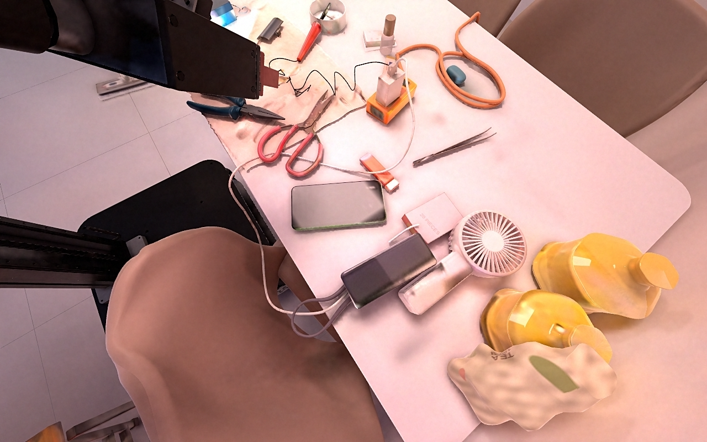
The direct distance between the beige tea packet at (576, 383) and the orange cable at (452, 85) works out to 50.9 cm.
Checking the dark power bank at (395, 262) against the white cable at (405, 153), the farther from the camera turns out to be the white cable.
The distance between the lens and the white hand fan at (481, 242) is 30.7 cm.
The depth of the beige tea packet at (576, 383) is 18.9 cm.
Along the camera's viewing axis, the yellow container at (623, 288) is 25.4 cm out.
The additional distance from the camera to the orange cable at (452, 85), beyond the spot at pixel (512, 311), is 18.6 cm.
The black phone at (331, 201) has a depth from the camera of 36.2 cm.
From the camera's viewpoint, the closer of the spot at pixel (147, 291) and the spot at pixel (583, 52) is the spot at pixel (147, 291).
